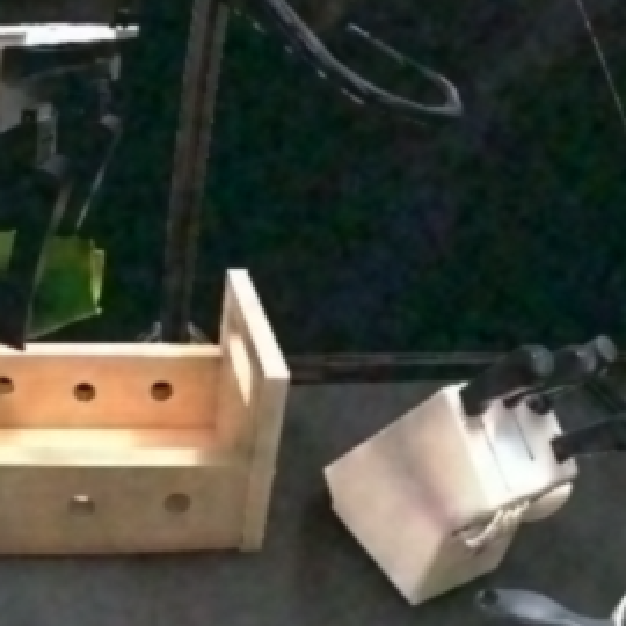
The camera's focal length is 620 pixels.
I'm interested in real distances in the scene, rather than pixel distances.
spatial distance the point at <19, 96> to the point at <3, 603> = 10 inches
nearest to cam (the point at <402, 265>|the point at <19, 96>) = The point at <19, 96>
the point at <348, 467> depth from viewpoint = 14 inches
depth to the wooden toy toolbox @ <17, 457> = 11 inches
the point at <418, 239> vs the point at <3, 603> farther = The point at <418, 239>
